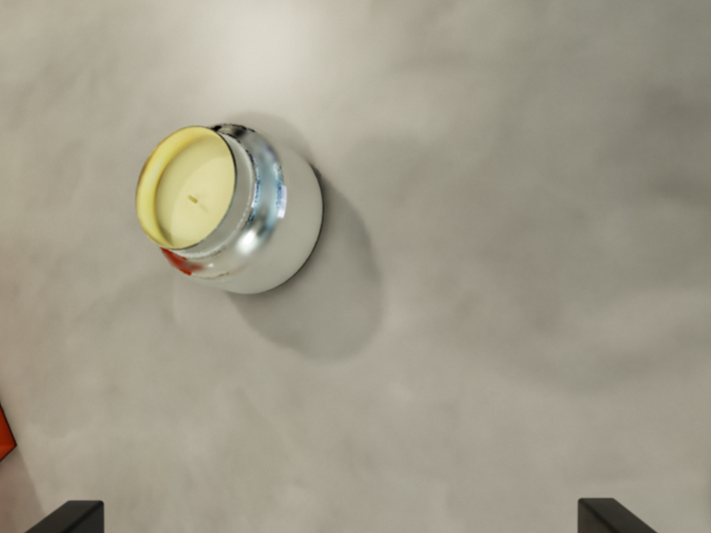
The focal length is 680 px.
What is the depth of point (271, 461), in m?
0.338
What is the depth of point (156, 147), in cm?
32.0
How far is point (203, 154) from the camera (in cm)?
32.5
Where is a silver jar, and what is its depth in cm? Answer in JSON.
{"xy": [216, 236], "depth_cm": 30.1}
